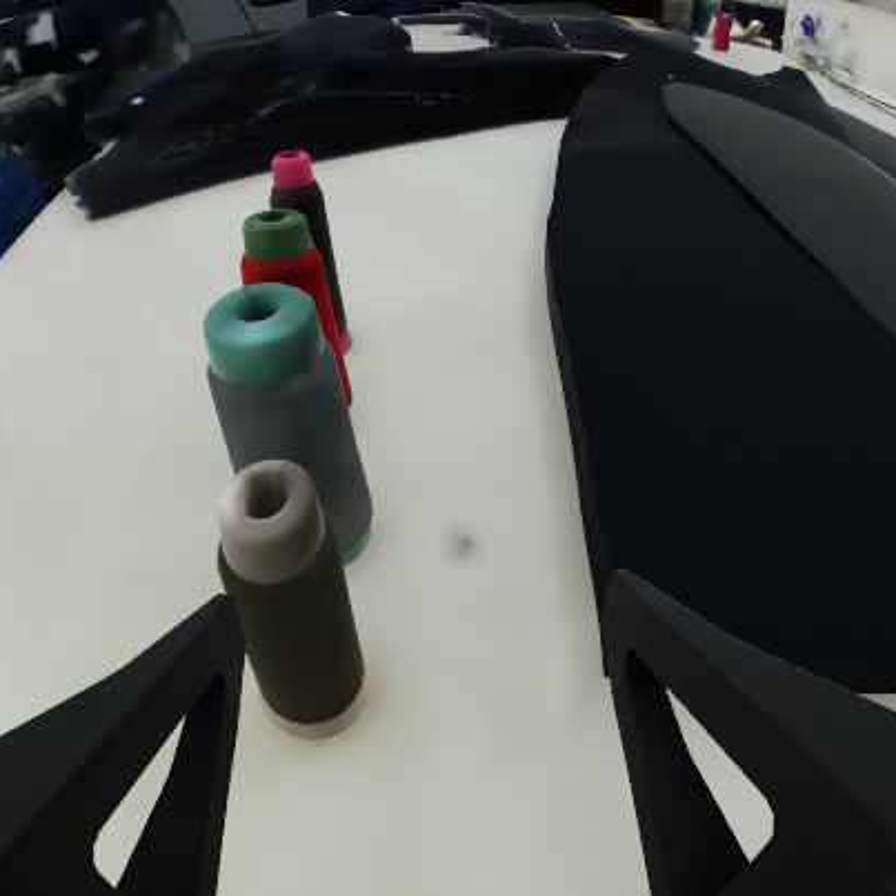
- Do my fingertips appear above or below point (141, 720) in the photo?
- Above
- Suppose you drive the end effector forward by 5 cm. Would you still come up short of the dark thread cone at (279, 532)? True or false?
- False
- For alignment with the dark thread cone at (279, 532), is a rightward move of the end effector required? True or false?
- False
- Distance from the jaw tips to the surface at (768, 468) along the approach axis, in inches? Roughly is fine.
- 4 in
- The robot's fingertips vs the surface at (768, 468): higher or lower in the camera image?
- Lower
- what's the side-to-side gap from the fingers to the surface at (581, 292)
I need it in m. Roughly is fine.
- 0.10 m right
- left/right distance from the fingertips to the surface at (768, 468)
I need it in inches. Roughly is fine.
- 6 in right
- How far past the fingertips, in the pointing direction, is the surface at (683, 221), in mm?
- 325 mm
